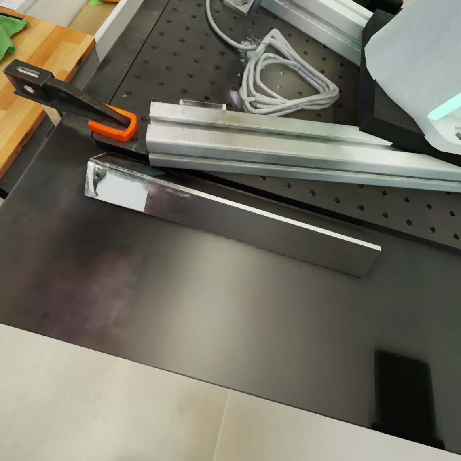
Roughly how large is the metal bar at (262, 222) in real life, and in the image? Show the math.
Real size ≈ 26.0 cm
Opposite edges: (86, 170), (376, 257)
Apparent size = √((376 - 86)² + (257 - 170)²) = 303 px
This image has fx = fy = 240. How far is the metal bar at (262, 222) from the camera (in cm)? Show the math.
Distance = focal length · real size / apparent size = 240 · 26.0 / 303 = 20.6 cm
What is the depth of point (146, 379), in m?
0.742
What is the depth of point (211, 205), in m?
0.201
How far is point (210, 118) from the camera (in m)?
0.195
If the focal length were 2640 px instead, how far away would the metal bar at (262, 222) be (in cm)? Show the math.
Distance = focal length · real size / apparent size = 2640 · 26.0 / 303 = 226.5 cm
